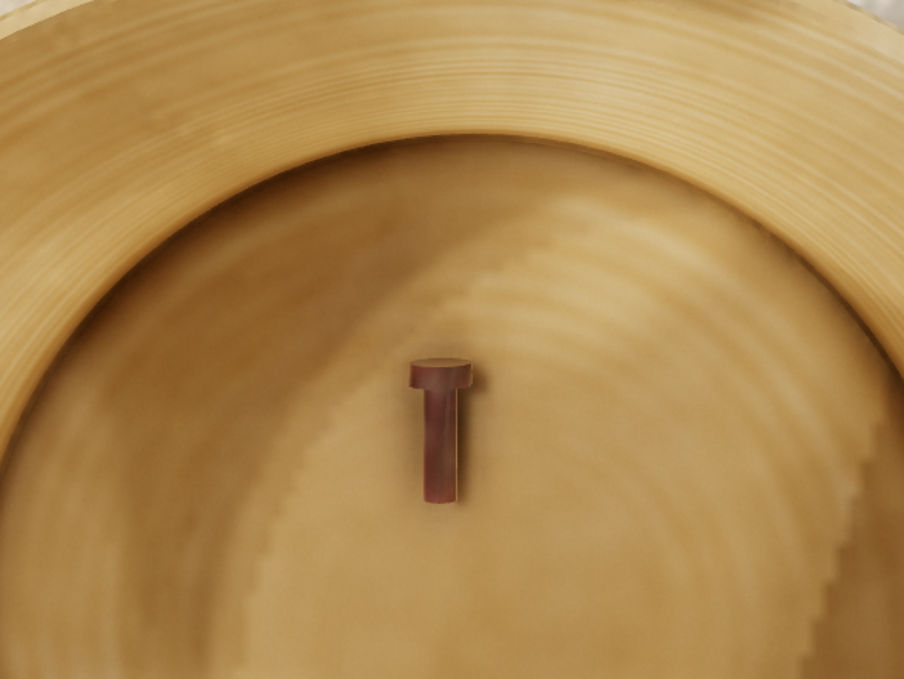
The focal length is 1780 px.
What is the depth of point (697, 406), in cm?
23.3
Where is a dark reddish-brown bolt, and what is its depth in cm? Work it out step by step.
Pixel: (439, 438)
Opposite edges: (439, 358), (439, 503)
Size in the image = 503 − 358 = 145 px
Actual size ≈ 1.9 cm
Depth = focal length × actual size ÷ size in the image = 1780 × 1.9 ÷ 145 = 23.3 cm
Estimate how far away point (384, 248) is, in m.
0.23
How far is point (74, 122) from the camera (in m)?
0.16
